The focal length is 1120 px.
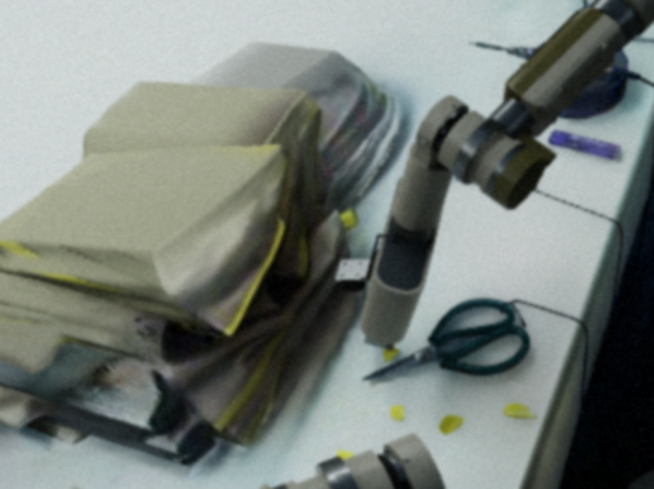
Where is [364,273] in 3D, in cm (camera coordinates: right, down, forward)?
(3.6, 2.8, 109.3)

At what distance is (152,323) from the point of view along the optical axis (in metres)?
1.093

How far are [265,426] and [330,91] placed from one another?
0.488 meters

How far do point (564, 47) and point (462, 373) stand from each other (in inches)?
14.40

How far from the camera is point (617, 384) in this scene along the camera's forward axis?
6.710 ft

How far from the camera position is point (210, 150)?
121.2 centimetres

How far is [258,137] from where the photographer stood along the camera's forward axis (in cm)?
122.2

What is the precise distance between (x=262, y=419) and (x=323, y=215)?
23.6cm

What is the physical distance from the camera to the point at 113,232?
1119mm

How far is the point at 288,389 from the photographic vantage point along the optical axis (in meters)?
1.162

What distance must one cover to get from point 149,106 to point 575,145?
0.514m

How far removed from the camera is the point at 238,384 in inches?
43.82

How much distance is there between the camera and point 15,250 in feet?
3.818

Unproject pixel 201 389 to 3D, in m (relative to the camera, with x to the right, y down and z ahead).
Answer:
(-0.125, 0.144, 1.098)

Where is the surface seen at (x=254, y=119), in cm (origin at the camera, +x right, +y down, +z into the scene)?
(-8.2, -14.2, 127.1)

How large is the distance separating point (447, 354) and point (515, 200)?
11.36 inches

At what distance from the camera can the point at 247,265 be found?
1099 millimetres
